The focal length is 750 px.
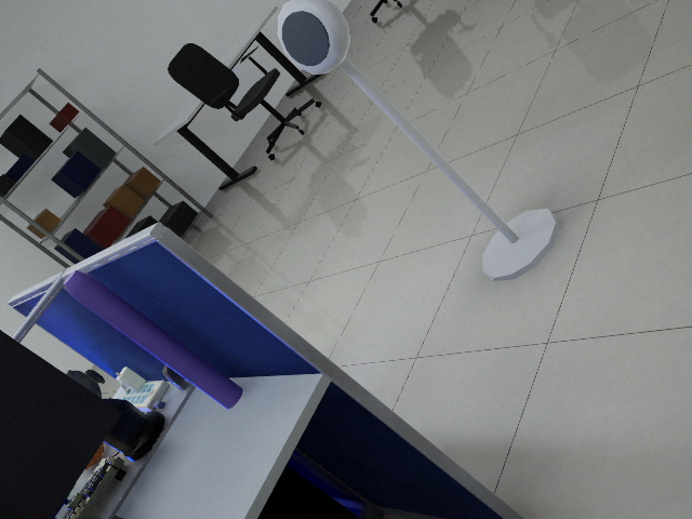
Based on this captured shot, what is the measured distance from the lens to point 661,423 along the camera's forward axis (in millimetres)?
1783

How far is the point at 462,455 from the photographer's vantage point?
2216mm

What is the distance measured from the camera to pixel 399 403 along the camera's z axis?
2.62 meters

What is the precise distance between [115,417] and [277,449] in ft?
1.63

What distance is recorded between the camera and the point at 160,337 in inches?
65.55

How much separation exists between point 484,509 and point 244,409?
621 millimetres

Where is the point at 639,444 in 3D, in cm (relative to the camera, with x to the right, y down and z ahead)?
(69.9, 44.2, 178.8)

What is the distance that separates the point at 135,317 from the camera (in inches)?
64.58

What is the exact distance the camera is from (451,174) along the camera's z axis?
2.54m

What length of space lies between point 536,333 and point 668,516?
2.600 feet

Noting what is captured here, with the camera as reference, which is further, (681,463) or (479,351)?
(479,351)

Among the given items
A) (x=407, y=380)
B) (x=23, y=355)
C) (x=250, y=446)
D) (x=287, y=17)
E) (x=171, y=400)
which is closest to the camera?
(x=250, y=446)

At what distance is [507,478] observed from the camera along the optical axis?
2.02m

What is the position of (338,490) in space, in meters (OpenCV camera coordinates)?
(-0.022, 0.715, 2.327)

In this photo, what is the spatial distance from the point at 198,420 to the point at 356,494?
654 millimetres

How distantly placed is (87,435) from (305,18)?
131.7 cm

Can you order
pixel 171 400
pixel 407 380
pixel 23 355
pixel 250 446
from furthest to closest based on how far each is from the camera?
1. pixel 407 380
2. pixel 171 400
3. pixel 23 355
4. pixel 250 446

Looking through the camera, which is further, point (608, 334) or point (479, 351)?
point (479, 351)

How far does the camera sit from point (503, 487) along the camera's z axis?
2.02 m

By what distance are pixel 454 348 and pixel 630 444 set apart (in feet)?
2.83

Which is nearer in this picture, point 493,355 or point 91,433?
point 91,433

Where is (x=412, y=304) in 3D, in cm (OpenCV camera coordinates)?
(26.7, 18.0, 301.3)

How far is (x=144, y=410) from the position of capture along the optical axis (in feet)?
7.05
